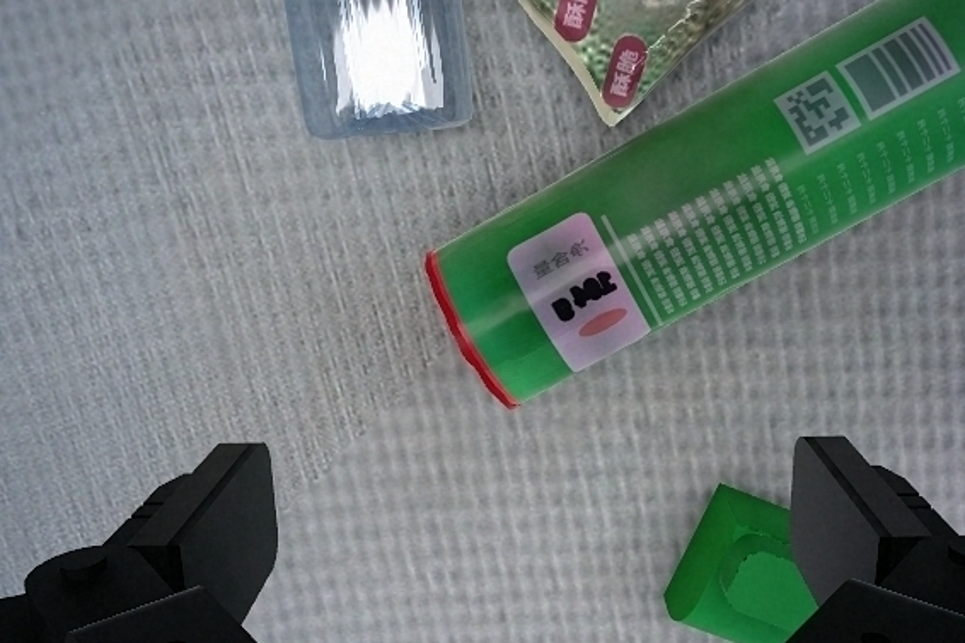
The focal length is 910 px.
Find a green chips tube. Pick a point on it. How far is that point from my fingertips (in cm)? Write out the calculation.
Where the fingertips would meet: pixel (532, 478), depth ≈ 15.5 cm
Green chips tube: pixel (802, 157), depth ≈ 28.9 cm
Forward = object depth - fingertip depth = 28.9 - 15.5 = 13.4 cm
Right of the fingertips ≈ 8.4 cm
Down from the fingertips ≈ -8.2 cm
Straight-line distance = sqrt(forward^2 + right^2 + down^2) = sqrt(13.4^2 + 8.4^2 + (-8.2)^2) = 17.8 cm
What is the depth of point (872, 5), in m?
0.304
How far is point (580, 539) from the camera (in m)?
0.394
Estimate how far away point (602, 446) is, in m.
0.383
